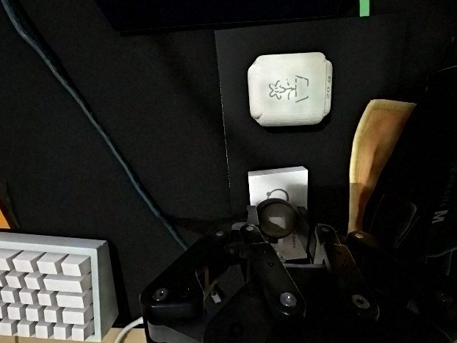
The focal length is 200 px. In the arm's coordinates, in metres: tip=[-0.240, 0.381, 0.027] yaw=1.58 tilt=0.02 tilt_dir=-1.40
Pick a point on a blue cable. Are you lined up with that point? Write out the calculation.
Blue cable: pixel (15, 21)
Where the gripper would land: (272, 208)
Gap right in the picture ≈ -0.203 m
Gap up in the picture ≈ 0.143 m
Picture right, in the arm's axes = (cos(yaw), sin(yaw)) = (cos(1.58), sin(1.58)) = (-0.009, 1.000)
Picture up, in the arm's axes = (-sin(yaw), cos(yaw)) = (-1.000, -0.009)
Move = gap right · picture right + gap up · picture up = -0.203 · (-0.009, 1.000) + 0.143 · (-1.000, -0.009) = (-0.141, -0.204) m
New position = tip + move = (-0.240, 0.381) + (-0.141, -0.204) = (-0.381, 0.177) m
Length of the move = √((-0.141)² + (-0.204)²) = 0.248 m
Lined up (within 0.02 m)? 0.248 ≥ 0.02, so no
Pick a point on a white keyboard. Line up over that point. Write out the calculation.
White keyboard: pixel (40, 292)
Where the gripper would land: (272, 208)
Gap right in the picture ≈ -0.236 m
Gap up in the picture ≈ -0.099 m
Picture right, in the arm's axes = (cos(yaw), sin(yaw)) = (cos(1.58), sin(1.58)) = (-0.009, 1.000)
Picture up, in the arm's axes = (-sin(yaw), cos(yaw)) = (-1.000, -0.009)
Move = gap right · picture right + gap up · picture up = -0.236 · (-0.009, 1.000) + (-0.099) · (-1.000, -0.009) = (0.101, -0.235) m
New position = tip + move = (-0.240, 0.381) + (0.101, -0.235) = (-0.139, 0.146) m
Length of the move = √(0.101² + (-0.235)²) = 0.256 m
Already lined up (within 0.02 m)? 0.256 ≥ 0.02, so no
